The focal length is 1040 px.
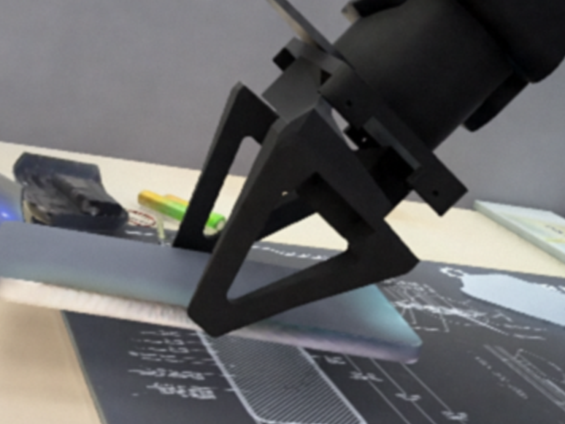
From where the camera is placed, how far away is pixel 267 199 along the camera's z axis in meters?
0.350

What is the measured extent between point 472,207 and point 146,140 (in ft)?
0.902

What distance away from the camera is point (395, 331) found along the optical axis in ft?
1.318

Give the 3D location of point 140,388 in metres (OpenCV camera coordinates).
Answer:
(-0.051, 0.063, 0.369)

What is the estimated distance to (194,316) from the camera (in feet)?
1.214

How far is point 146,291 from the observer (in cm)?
37.9

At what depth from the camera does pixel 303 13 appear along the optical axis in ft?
2.470

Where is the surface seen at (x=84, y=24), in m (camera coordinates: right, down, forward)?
(-0.135, -0.128, 0.704)

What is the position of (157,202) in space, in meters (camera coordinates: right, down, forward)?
(-0.074, -0.006, 0.614)

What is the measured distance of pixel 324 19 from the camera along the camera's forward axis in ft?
2.492

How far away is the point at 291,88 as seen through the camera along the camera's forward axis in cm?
38.3

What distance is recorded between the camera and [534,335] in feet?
1.780

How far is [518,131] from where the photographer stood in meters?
0.840
